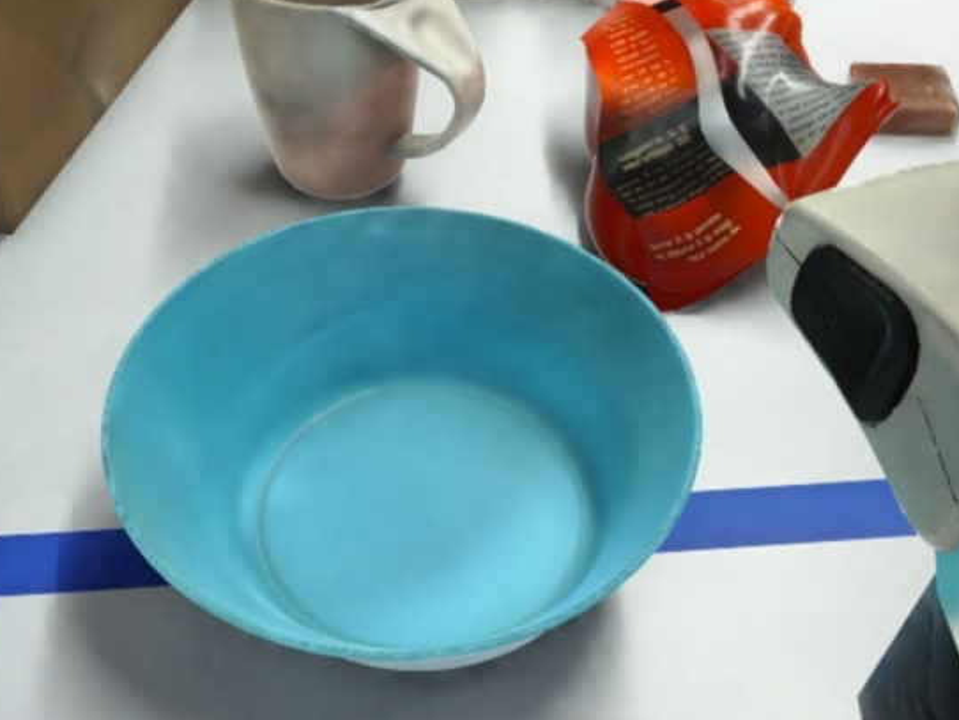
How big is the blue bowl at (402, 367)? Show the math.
Physical span ≈ 17.5 cm
Edge pixels: (115, 368), (688, 499)
Span in pixels = √((688 - 115)² + (499 - 368)²) = 588 px
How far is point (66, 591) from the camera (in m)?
0.382
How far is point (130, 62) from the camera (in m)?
0.607
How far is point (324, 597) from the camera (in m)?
0.376
